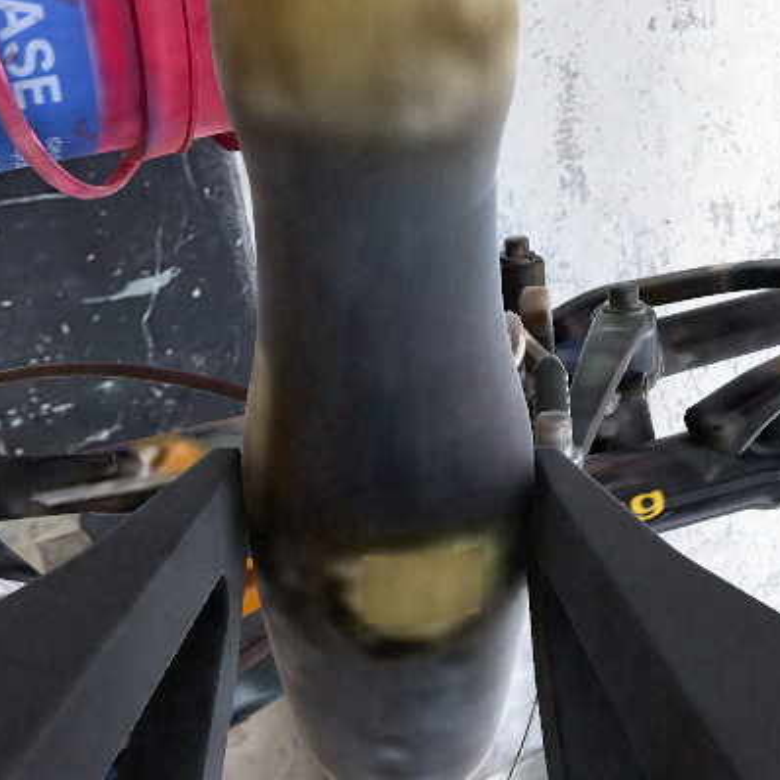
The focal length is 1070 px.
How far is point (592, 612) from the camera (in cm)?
8.7
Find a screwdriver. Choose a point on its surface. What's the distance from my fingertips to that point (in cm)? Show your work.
Where the fingertips would meet: at (386, 492), depth: about 12.3 cm
Screwdriver: at (434, 426), depth: about 9.8 cm
Forward = object depth - fingertip depth = 9.8 - 12.3 = -2.5 cm
Right of the fingertips: about 0.5 cm
Down from the fingertips: about -0.9 cm
Distance = sqrt(forward^2 + right^2 + down^2) = sqrt((-2.5)^2 + 0.5^2 + (-0.9)^2) = 2.7 cm
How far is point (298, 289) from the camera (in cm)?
9.1
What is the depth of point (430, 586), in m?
0.109
